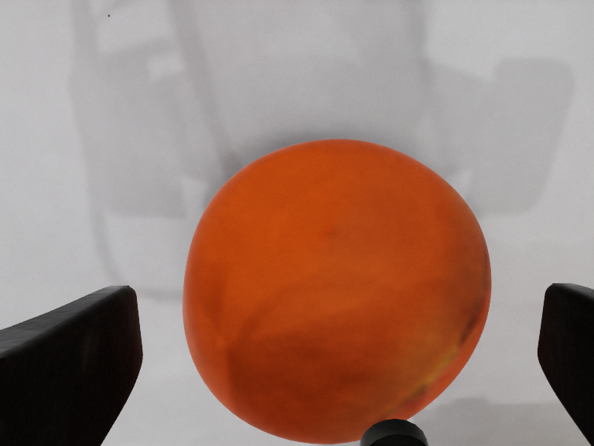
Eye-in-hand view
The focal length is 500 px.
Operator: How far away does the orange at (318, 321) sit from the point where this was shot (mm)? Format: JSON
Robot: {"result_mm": 112}
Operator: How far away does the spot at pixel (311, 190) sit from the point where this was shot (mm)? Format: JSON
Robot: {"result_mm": 132}
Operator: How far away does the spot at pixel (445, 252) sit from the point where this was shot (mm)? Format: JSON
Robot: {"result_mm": 119}
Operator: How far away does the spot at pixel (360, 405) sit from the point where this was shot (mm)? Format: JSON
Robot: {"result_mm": 111}
